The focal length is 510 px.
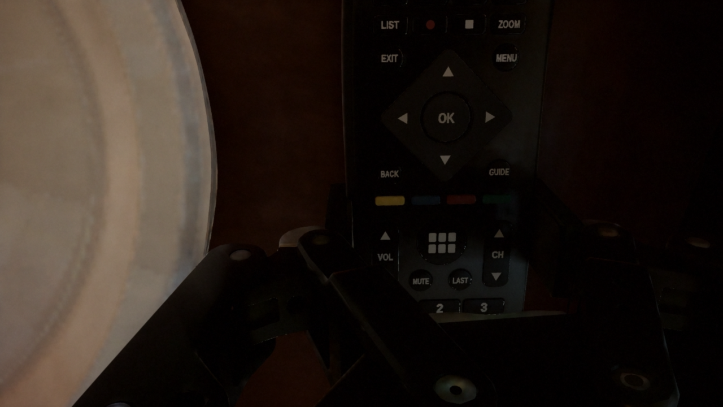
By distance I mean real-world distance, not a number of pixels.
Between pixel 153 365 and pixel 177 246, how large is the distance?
0.209 feet

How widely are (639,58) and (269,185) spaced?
0.14 metres

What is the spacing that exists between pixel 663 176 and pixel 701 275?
0.09 meters

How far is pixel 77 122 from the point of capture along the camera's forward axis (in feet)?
0.51

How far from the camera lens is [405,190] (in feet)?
0.48

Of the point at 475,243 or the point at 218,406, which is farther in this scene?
the point at 475,243

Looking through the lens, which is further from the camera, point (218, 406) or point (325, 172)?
point (325, 172)

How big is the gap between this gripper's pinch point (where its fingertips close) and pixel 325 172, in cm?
4.3

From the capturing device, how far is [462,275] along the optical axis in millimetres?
153

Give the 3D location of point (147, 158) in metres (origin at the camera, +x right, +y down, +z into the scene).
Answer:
(-0.059, -0.012, 0.140)

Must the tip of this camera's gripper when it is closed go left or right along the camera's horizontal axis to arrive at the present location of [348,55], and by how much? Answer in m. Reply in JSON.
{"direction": "left", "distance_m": 0.027}

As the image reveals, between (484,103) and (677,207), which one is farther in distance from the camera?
(677,207)

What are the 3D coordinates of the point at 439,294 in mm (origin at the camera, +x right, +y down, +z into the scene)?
(24, 28, 156)

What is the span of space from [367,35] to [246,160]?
75 millimetres

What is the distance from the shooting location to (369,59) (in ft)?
0.44

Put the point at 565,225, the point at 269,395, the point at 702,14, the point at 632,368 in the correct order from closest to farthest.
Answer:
the point at 632,368 → the point at 565,225 → the point at 702,14 → the point at 269,395

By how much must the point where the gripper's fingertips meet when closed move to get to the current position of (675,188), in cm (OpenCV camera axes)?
(9.6, -0.6, 2.2)

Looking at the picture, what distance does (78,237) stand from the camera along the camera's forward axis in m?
0.16

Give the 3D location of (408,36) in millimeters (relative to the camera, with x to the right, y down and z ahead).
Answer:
(12, -44, 134)

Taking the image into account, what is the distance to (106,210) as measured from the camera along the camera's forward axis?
0.508ft

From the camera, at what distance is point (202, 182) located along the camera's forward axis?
0.14 meters

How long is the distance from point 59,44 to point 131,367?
115 millimetres

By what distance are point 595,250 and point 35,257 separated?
15.9 centimetres

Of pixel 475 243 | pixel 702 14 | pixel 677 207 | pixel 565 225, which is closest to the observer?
pixel 565 225

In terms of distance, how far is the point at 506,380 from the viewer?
0.08 metres

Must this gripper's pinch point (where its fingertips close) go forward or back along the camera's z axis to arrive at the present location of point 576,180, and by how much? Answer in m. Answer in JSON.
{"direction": "forward", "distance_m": 0.021}

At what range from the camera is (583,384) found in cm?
7.8
